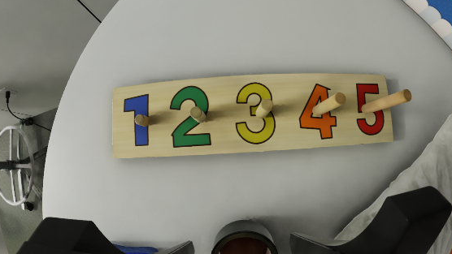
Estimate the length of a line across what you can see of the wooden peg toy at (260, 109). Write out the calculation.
Physical span: about 5.3 cm
Edges: (259, 74), (263, 150)
Span in pixels = sqrt((263 - 259)^2 + (150 - 74)^2) = 76 px
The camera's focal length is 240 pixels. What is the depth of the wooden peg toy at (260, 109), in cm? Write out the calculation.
Depth = focal length * physical span / span in pixels = 240 * 5.3 / 76 = 16.7 cm
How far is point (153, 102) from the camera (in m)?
0.164
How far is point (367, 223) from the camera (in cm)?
14.3
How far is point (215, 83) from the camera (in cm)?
16.3
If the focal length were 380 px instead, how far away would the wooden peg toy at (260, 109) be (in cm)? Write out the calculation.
Depth = focal length * physical span / span in pixels = 380 * 5.3 / 76 = 26.5 cm
